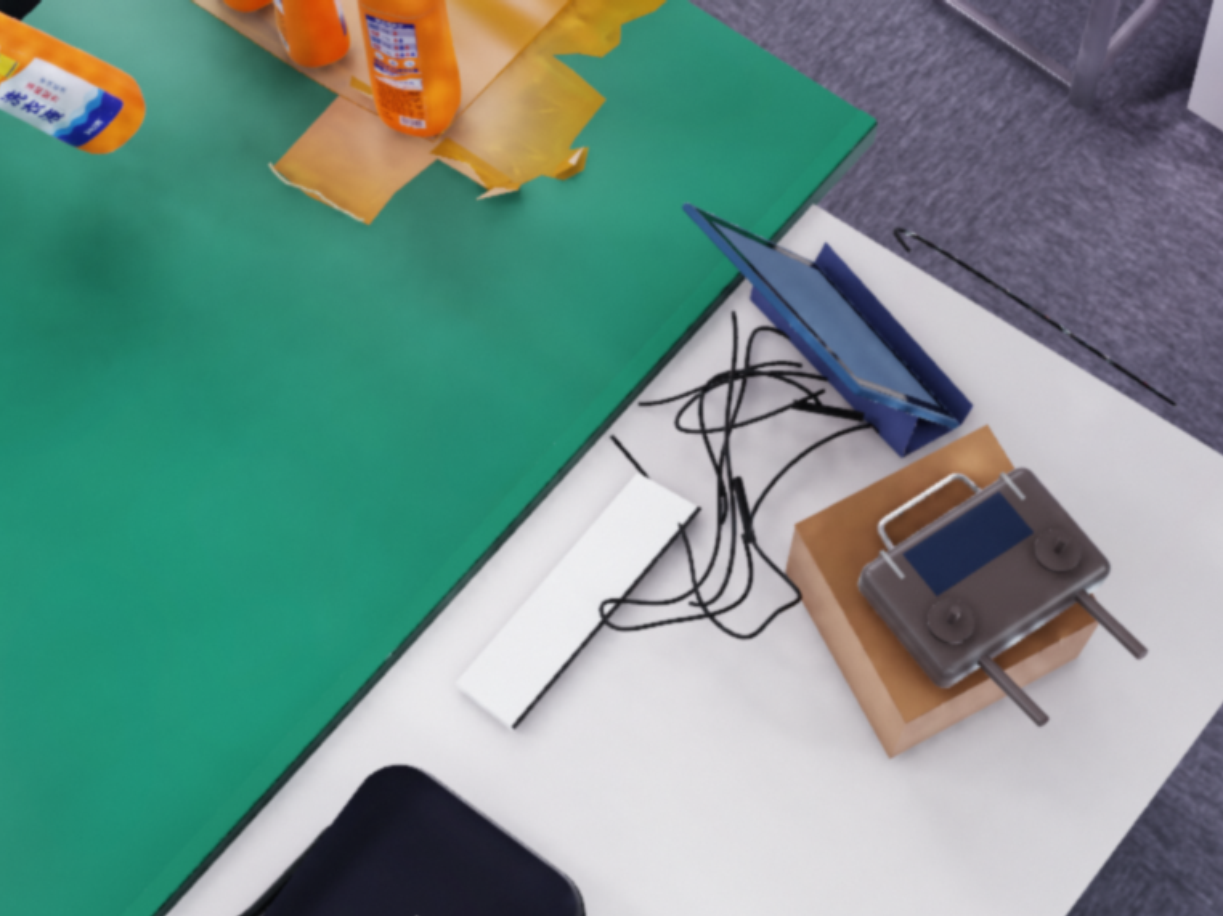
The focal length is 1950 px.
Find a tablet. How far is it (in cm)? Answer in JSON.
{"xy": [806, 307], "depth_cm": 183.1}
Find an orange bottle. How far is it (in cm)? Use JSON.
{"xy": [24, 64], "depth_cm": 185.4}
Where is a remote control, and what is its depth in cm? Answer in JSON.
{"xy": [1042, 567], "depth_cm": 167.5}
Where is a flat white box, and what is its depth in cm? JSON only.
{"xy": [607, 546], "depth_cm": 185.8}
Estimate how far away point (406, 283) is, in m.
1.974
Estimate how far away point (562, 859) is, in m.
1.762
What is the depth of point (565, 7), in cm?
208.6
